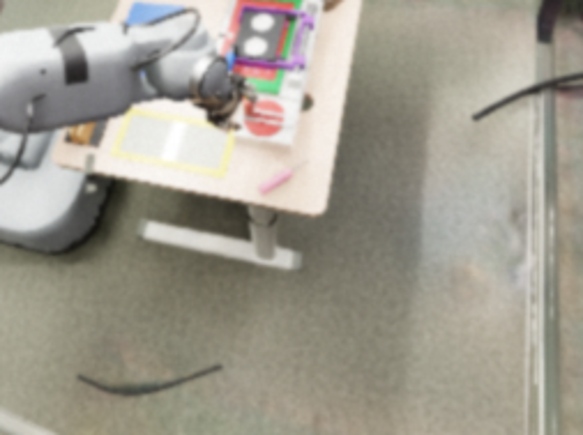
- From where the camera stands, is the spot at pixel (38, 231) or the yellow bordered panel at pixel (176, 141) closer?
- Looks like the yellow bordered panel at pixel (176, 141).
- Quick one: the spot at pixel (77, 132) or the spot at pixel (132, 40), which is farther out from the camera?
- That would be the spot at pixel (77, 132).
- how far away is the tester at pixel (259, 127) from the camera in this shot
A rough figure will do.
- It's 93 centimetres away.
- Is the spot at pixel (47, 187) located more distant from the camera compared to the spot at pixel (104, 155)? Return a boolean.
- True
